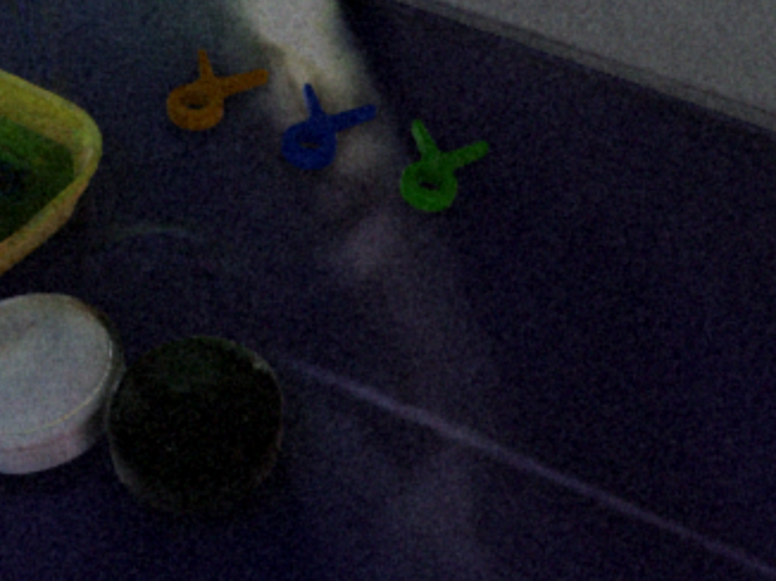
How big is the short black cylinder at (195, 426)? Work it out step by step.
Real size ≈ 14.1 cm
Edges: (195, 335), (195, 514)
Apparent size = 514 - 335 = 179 px
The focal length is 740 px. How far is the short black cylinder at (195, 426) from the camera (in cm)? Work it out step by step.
Depth = focal length * real size / apparent size = 740 * 14.1 / 179 = 58.3 cm
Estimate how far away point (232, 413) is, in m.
0.58
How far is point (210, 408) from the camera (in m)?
0.58
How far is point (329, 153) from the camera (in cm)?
85.9
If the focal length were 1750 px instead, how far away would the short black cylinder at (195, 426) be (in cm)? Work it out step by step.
Depth = focal length * real size / apparent size = 1750 * 14.1 / 179 = 137.8 cm
